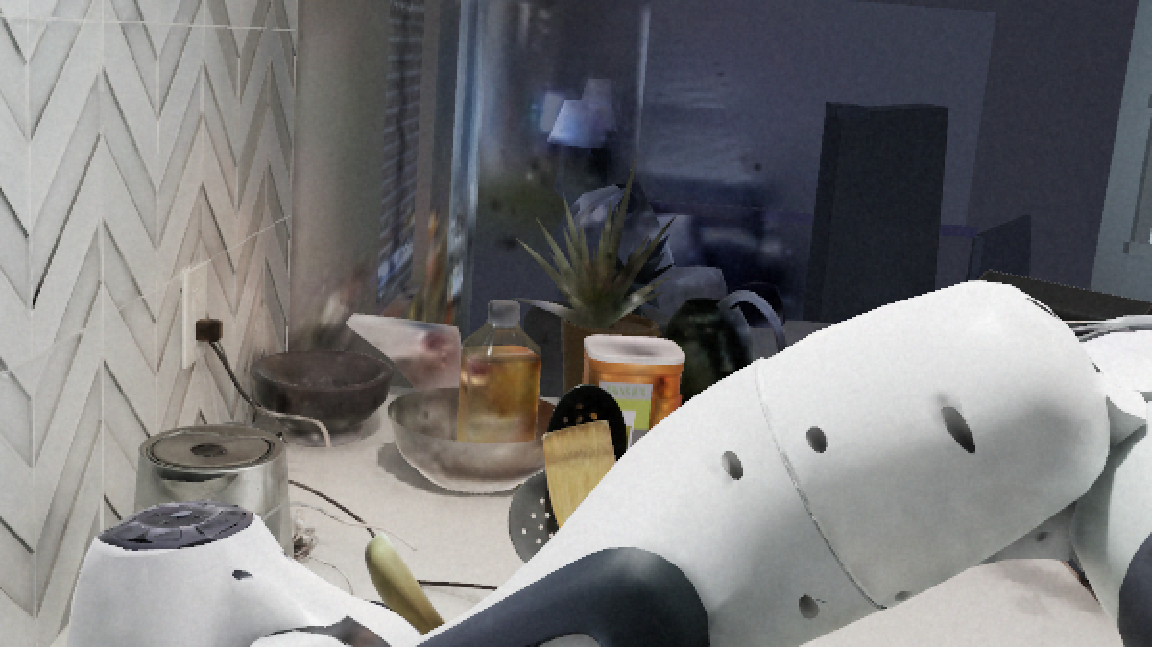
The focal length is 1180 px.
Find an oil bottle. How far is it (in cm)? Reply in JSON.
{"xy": [511, 392], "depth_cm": 160.6}
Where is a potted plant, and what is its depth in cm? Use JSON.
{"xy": [609, 308], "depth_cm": 190.6}
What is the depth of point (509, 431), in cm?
161.8
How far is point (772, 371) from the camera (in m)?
0.460
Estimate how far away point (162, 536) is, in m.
0.530
